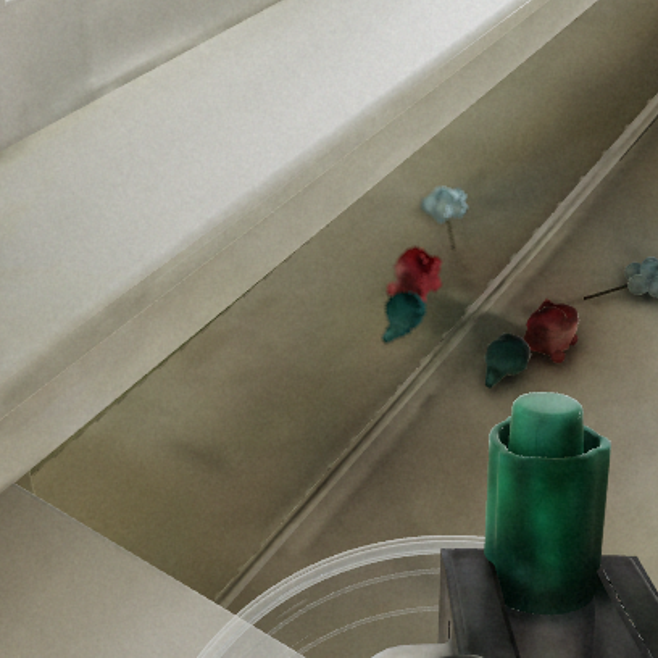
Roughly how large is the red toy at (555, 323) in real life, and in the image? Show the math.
Physical span ~ 3.7 cm
Edges: (540, 353), (566, 305)
Span in pixels = sqrt((566 - 540)**2 + (353 - 305)**2) = 55 px
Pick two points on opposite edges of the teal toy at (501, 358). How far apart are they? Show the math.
Physical span ~ 3.0 cm
Edges: (487, 366), (527, 345)
Span in pixels = sqrt((527 - 487)**2 + (366 - 345)**2) = 45 px
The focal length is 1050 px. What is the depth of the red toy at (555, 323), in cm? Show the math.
Depth = focal length * physical span / span in pixels = 1050 * 3.7 / 55 = 70.6 cm
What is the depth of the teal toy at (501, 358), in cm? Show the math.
Depth = focal length * physical span / span in pixels = 1050 * 3.0 / 45 = 70.0 cm
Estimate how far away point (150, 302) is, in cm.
30.9
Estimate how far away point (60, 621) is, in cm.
29.8
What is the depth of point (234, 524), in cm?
52.5
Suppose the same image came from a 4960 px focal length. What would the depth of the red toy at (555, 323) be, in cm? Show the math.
Depth = focal length * physical span / span in pixels = 4960 * 3.7 / 55 = 333.7 cm
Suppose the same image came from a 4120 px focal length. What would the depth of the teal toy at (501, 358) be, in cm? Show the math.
Depth = focal length * physical span / span in pixels = 4120 * 3.0 / 45 = 274.7 cm
